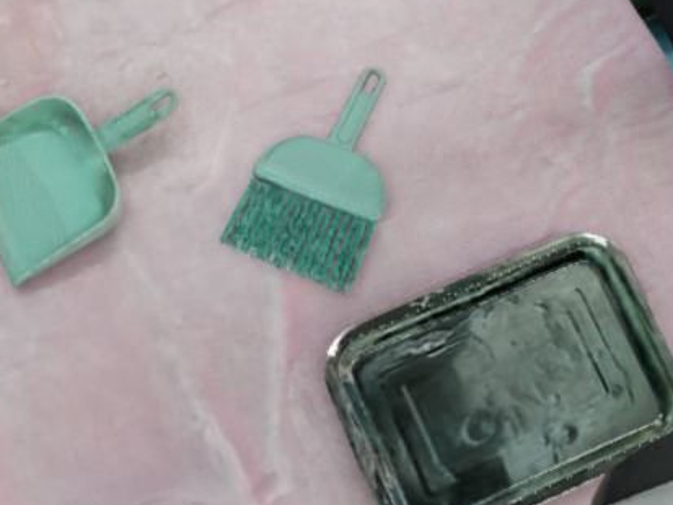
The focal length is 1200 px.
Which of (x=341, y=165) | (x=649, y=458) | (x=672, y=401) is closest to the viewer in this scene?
(x=649, y=458)

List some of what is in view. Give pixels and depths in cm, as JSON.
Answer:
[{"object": "green dustpan", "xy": [20, 206], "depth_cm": 105.1}, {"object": "green brush", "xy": [318, 160], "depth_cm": 103.7}, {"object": "steel tray", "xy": [427, 386], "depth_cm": 97.6}]

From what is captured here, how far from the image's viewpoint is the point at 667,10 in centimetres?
138.1

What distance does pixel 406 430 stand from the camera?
0.967 m

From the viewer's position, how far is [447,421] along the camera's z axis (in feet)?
3.172

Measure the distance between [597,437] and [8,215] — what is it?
533 millimetres

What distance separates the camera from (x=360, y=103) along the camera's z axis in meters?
1.052

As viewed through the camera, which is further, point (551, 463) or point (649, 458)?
point (551, 463)

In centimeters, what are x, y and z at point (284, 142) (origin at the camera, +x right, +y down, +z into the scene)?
(-4.5, -9.5, 104.5)

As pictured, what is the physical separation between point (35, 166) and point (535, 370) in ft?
1.537

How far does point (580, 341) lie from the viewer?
3.203ft

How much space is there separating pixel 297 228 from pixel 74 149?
216mm

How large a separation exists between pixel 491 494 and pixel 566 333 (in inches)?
5.68

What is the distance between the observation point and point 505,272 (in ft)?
3.218

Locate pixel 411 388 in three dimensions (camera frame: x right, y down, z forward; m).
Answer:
(0.061, 0.110, 0.977)

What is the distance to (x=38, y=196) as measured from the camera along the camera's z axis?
1052mm

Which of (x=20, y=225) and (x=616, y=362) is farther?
(x=20, y=225)

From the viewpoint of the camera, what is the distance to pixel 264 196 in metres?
1.035
